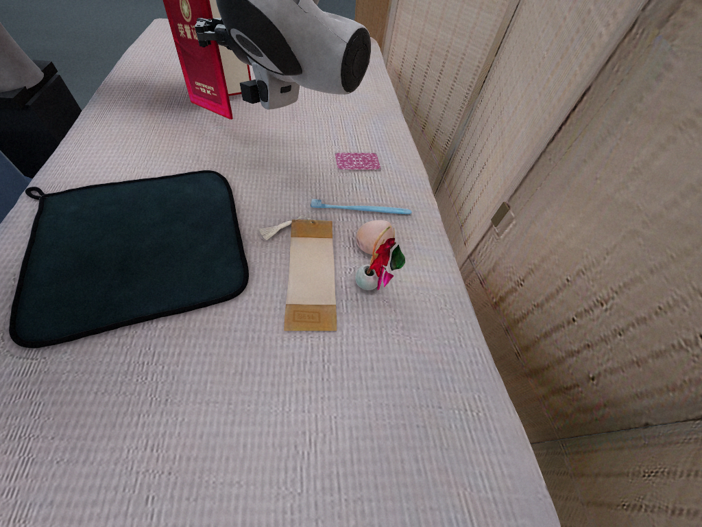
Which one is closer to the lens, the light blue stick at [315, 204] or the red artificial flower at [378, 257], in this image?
The red artificial flower.
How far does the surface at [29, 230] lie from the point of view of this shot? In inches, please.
18.9 inches.
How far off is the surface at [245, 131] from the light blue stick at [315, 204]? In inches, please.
11.0 inches.
